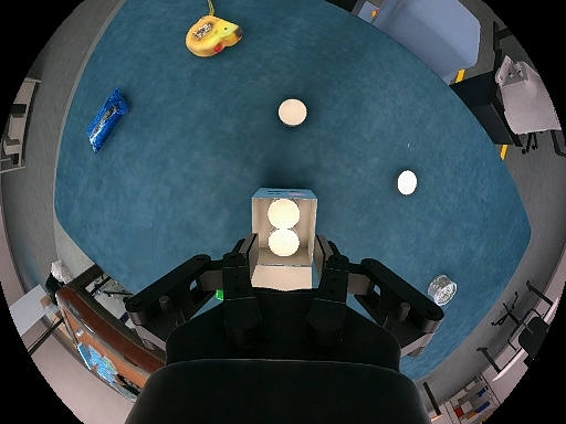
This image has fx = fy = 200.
Not the pixel distance, the real one: how far is the blue snack packet at (117, 104) from the yellow tape measure at (210, 44)? No need to be exact. Tell me briefly.
=> About 19 cm.
If I drew a straight line from the clear round tub at (439, 283) to the tea light at (401, 186), how long would it be? No need to be exact. Tell me briefly.
=> approx 24 cm
Now find how far the spot at pixel (56, 203) is from the spot at pixel (354, 337). No need to be exact. Tell me briefly.
=> The distance is about 72 cm.
depth of the clear round tub at (439, 283)
No need to be exact. Tell me briefly.
=> 31 cm or so.
